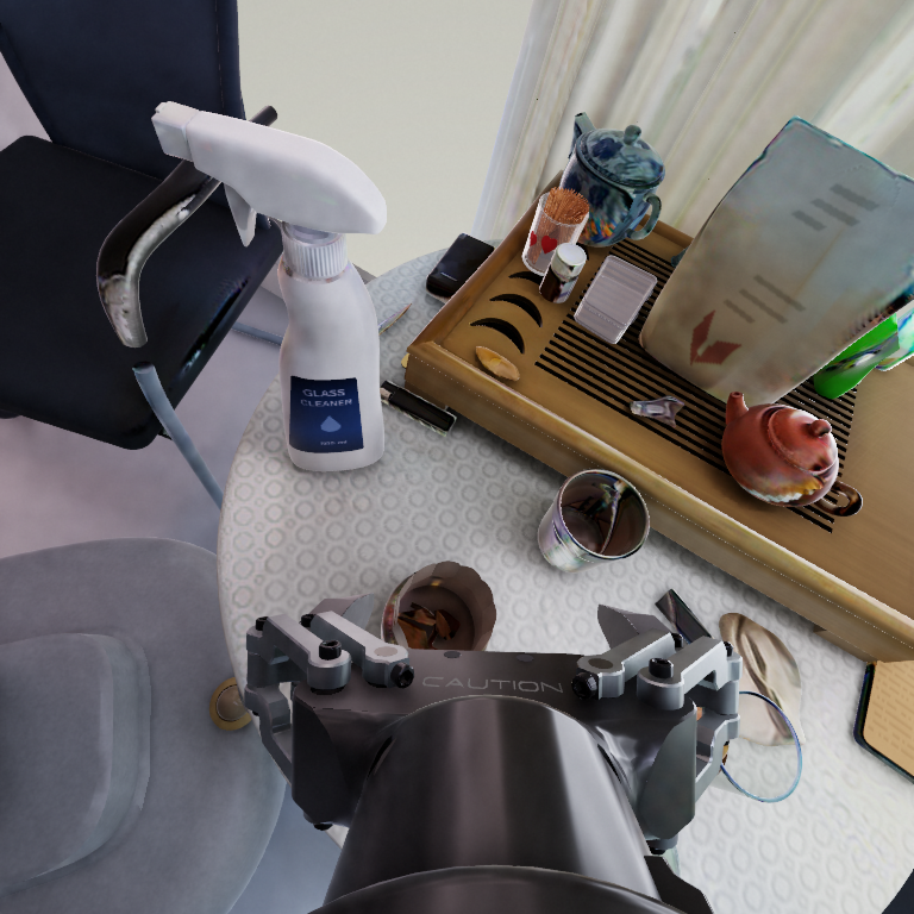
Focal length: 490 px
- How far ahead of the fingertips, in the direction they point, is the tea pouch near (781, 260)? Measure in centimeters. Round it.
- I'd say 13 cm.
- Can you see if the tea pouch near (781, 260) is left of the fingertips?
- no
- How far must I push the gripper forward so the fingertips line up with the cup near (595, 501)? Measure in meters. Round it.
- 0.19 m or so.
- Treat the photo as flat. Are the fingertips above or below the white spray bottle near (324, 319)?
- In the photo, the fingertips are below the white spray bottle near (324, 319).
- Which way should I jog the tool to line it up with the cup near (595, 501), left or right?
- Easy: right.
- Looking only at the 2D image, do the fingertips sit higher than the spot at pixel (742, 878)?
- Yes.
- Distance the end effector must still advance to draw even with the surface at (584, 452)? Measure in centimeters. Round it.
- The surface at (584, 452) is 17 cm ahead.
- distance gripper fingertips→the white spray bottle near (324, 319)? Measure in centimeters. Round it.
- 16 cm.
